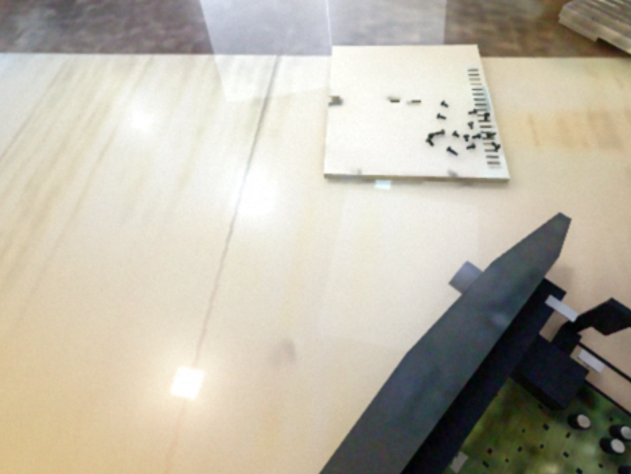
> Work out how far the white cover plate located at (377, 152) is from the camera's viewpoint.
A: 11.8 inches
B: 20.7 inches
A
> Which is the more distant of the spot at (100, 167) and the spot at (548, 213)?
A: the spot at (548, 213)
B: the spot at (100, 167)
B
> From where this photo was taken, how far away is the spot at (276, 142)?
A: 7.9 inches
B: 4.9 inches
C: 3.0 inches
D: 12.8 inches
D
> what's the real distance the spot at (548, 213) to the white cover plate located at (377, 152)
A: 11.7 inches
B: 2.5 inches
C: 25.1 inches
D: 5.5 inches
D
